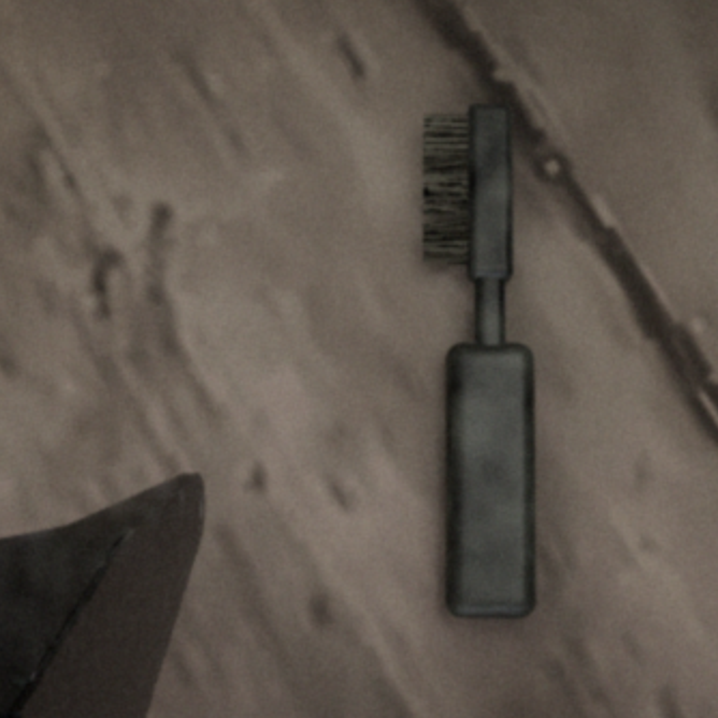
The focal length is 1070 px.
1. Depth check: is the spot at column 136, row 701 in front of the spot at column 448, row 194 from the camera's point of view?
Yep.
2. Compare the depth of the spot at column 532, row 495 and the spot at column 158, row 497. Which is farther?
spot at column 532, row 495
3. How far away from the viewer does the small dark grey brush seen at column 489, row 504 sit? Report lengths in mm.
195
